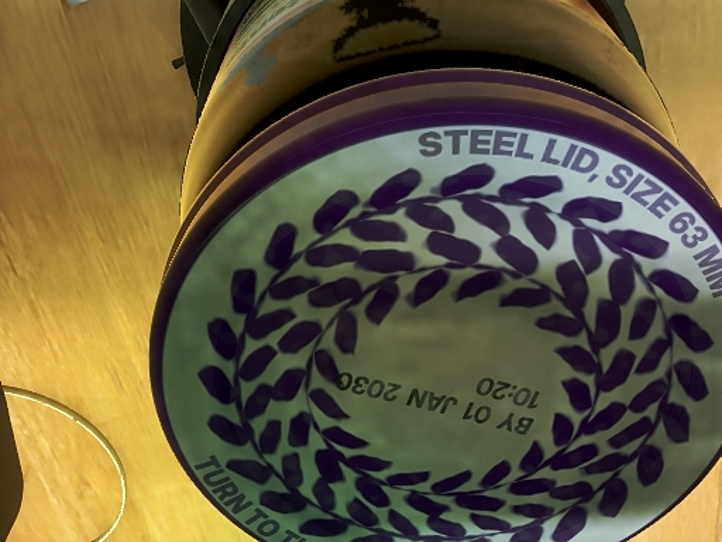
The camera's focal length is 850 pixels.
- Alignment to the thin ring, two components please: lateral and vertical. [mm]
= left by 101, down by 114
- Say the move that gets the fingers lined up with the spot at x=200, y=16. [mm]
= left by 40, up by 11
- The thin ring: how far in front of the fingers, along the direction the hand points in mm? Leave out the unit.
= 120
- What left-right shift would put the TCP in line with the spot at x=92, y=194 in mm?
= left by 78
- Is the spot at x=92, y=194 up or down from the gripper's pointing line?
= down
